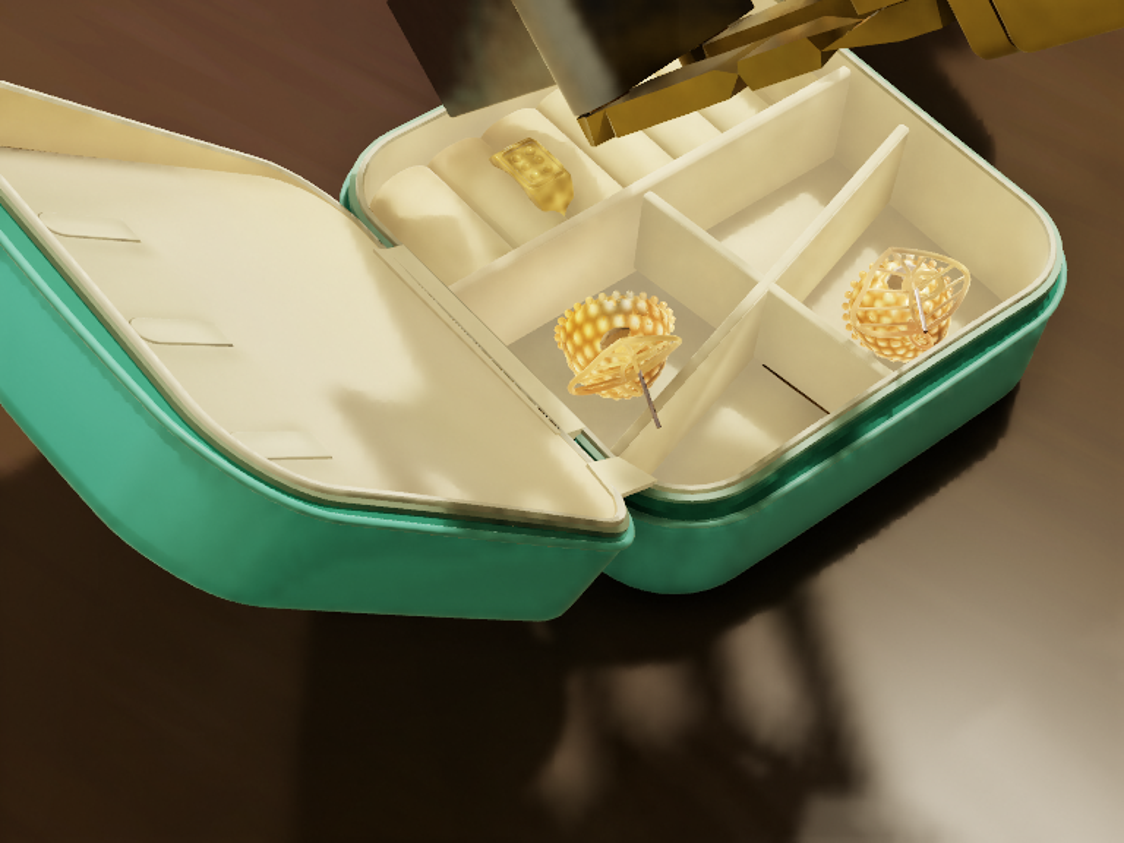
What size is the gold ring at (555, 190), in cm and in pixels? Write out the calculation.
True size ~ 1.5 cm
Edge pixels: (508, 146), (569, 203)
Size in pixels = sqrt((569 - 508)**2 + (203 - 146)**2) = 83 px
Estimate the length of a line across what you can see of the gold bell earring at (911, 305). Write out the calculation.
True size ~ 1.7 cm
Edge pixels: (856, 281), (951, 323)
Size in pixels = sqrt((951 - 856)**2 + (323 - 281)**2) = 104 px
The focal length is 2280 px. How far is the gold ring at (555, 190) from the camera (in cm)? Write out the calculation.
Distance from the camera = focal length * true size / size in pixels = 2280 * 1.5 / 83 = 41.2 cm
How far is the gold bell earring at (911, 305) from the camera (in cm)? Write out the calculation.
Distance from the camera = focal length * true size / size in pixels = 2280 * 1.7 / 104 = 37.3 cm
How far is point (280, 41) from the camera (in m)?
0.443
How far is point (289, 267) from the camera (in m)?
0.347
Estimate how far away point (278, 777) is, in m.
0.344
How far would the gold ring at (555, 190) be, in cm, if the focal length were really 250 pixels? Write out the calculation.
Distance from the camera = focal length * true size / size in pixels = 250 * 1.5 / 83 = 4.5 cm
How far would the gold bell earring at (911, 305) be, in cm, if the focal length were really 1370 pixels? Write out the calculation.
Distance from the camera = focal length * true size / size in pixels = 1370 * 1.7 / 104 = 22.4 cm
